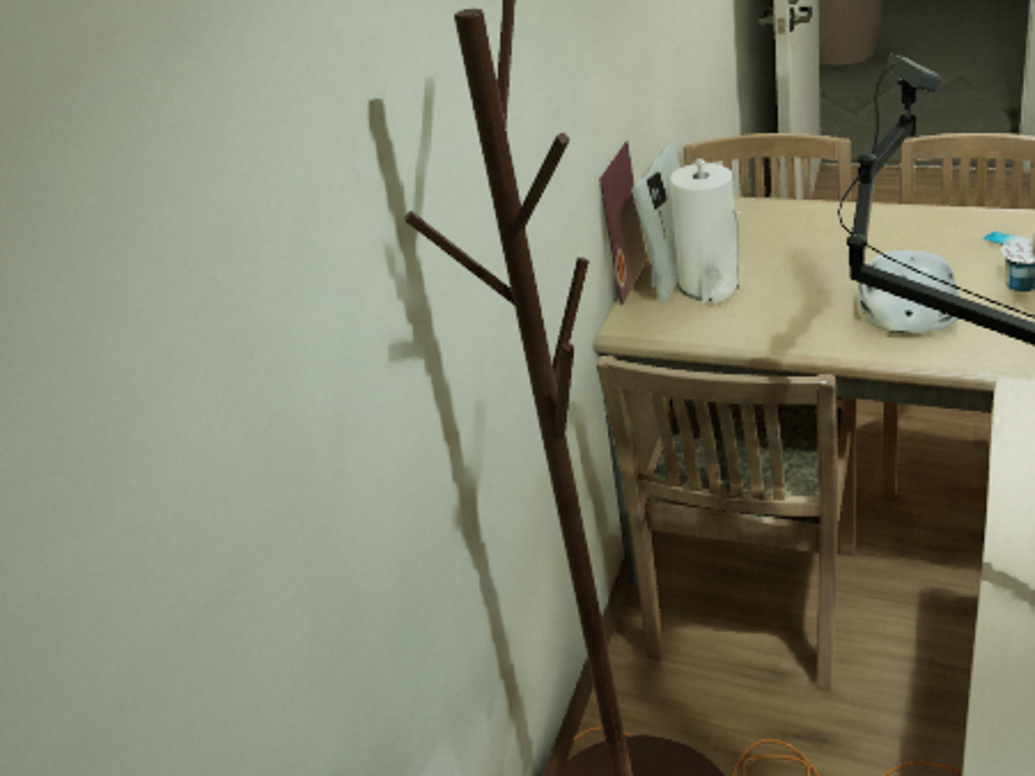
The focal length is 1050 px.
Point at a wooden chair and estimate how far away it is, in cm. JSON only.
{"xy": [756, 453], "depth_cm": 209.7}
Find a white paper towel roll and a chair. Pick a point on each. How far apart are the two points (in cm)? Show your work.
White paper towel roll: at (703, 235), depth ~ 236.4 cm
Chair: at (781, 148), depth ~ 299.1 cm
Difference in the image plane ~ 38.1 cm
Depth difference = 299.1 - 236.4 = 62.7 cm
Distance = sqrt(difference in the image plane**2 + depth difference**2) = sqrt(38.1**2 + 62.7**2) = 73.4 cm
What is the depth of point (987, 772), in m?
1.280
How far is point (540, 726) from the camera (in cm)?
213.0
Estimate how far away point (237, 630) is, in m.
1.177
